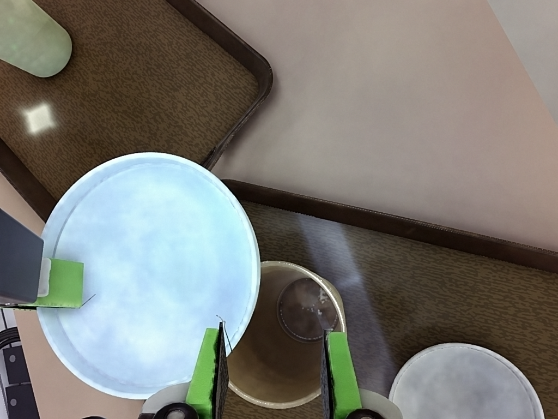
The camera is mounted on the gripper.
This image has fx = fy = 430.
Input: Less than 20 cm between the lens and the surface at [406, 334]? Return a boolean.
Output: false
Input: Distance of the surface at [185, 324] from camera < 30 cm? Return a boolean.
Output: true
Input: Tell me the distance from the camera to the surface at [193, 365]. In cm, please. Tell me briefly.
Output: About 20.9 cm from the camera.
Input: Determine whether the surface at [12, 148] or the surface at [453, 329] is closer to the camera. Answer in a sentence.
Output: I'd say the surface at [453, 329].
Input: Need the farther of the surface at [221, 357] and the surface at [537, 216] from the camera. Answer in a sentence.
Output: The more distant is the surface at [537, 216].
